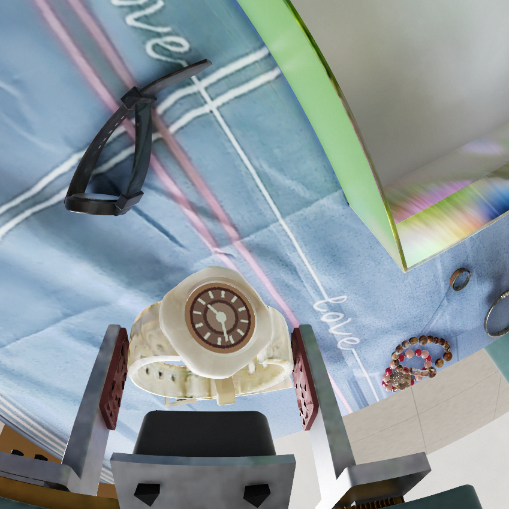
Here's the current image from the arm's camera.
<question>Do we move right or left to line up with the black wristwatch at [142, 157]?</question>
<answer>My answer: left.</answer>
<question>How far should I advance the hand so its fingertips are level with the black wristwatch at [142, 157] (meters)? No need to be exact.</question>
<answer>Approximately 0.08 m.</answer>
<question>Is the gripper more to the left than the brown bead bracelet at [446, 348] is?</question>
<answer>Yes</answer>
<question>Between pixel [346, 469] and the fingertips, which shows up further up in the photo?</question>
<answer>The fingertips are further up in the photo.</answer>
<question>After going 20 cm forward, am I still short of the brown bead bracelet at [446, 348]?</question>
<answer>No</answer>
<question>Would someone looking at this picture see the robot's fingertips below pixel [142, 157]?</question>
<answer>Yes.</answer>
